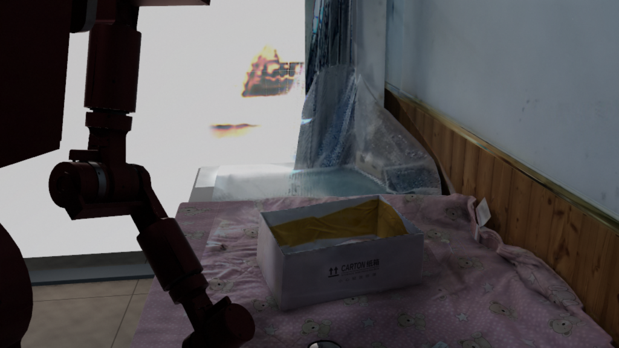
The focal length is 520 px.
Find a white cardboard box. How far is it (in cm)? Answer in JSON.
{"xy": [313, 278], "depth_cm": 105.4}
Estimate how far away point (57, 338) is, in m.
1.909
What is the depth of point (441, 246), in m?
1.318
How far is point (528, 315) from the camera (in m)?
1.002
